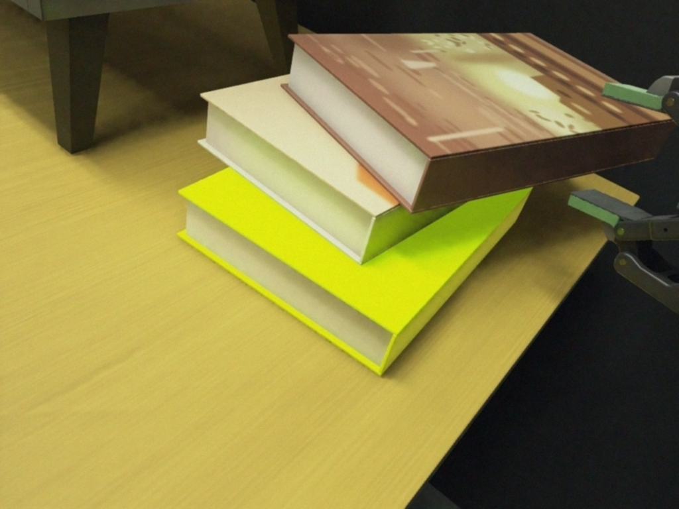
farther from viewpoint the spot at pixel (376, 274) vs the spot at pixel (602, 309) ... The spot at pixel (602, 309)
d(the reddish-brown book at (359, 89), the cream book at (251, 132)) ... 80 mm
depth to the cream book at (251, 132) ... 384 mm
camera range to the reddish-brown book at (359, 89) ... 361 mm
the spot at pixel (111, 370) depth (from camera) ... 307 mm
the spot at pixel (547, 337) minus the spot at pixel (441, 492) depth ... -295 mm
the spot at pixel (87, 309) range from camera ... 336 mm
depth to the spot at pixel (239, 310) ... 360 mm
